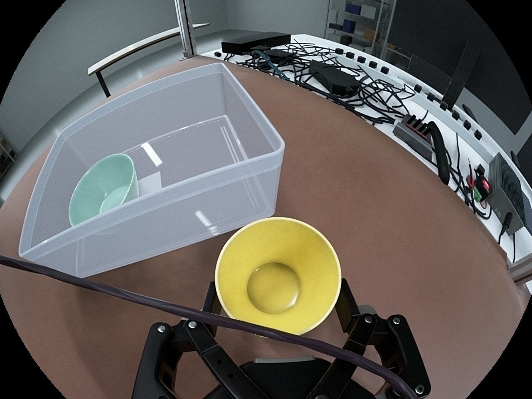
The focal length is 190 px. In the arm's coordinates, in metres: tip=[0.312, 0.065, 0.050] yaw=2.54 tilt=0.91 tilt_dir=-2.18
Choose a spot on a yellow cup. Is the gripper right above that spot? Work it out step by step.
Yellow cup: at (251, 286)
Where the gripper would land: (275, 284)
Gap right in the image ≈ -0.024 m
Gap up in the image ≈ -0.002 m
Image right, in the arm's axes = (cos(yaw), sin(yaw)) = (cos(2.54), sin(2.54)) = (-0.824, 0.566)
Image up, in the arm's axes = (-sin(yaw), cos(yaw)) = (-0.566, -0.824)
Move = gap right × image right + gap up × image up = -0.024 × (-0.824, 0.566) + (-0.002) × (-0.566, -0.824) = (0.021, -0.012) m
Target = tip + move = (0.312, 0.065) + (0.021, -0.012) = (0.333, 0.053) m
Distance to move = √(0.021² + (-0.012)²) = 0.024 m
Lined up (within 0.02 m)? 0.024 ≥ 0.02, so no
